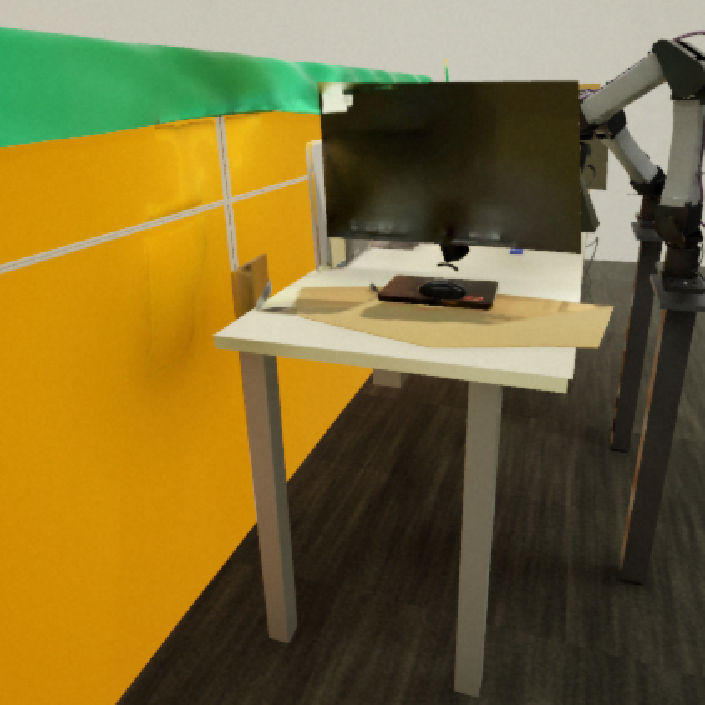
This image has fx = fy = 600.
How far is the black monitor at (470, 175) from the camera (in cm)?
115.3
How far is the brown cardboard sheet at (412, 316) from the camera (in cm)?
109.5
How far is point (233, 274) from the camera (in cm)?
133.4
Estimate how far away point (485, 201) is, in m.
1.14
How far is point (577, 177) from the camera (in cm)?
107.4
